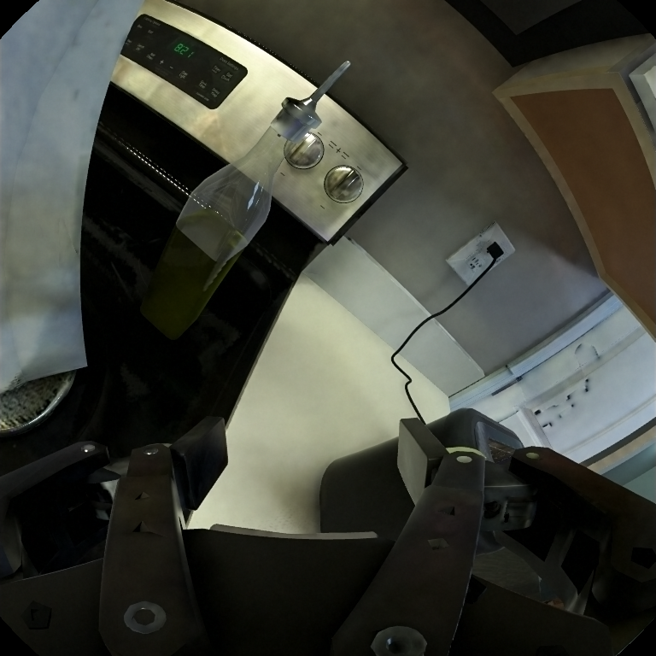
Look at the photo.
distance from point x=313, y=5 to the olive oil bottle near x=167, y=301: 50 centimeters
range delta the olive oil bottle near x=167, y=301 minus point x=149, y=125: -9 centimeters
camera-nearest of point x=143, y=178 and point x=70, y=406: Point x=70, y=406
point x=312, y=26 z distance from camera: 31 centimeters
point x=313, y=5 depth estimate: 28 centimeters
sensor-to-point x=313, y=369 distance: 44 centimeters
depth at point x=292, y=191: 37 centimeters
